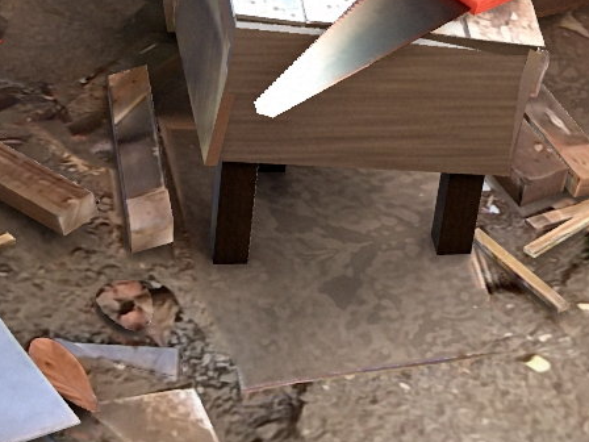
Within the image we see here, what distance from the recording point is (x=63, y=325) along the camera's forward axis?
2532 millimetres

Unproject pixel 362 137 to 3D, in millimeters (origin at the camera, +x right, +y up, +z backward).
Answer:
(73, 90, -2531)

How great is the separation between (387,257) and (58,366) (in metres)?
0.42

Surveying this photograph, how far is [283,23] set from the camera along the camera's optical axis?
2403 mm

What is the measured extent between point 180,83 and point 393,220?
34.8cm

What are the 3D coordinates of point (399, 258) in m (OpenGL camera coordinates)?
(0.119, -0.042, -2.667)

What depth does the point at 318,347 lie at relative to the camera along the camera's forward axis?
99.91 inches

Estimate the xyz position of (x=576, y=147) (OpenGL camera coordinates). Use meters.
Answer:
(0.335, 0.087, -2.803)

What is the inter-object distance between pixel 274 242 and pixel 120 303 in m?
0.21

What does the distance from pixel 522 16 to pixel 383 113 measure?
180 millimetres

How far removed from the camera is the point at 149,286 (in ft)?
8.53

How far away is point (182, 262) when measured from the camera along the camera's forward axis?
262.9 centimetres

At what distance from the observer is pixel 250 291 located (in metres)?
2.60

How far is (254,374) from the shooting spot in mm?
2502

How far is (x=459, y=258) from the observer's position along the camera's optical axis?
2.67 metres

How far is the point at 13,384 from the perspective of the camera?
2.39 meters
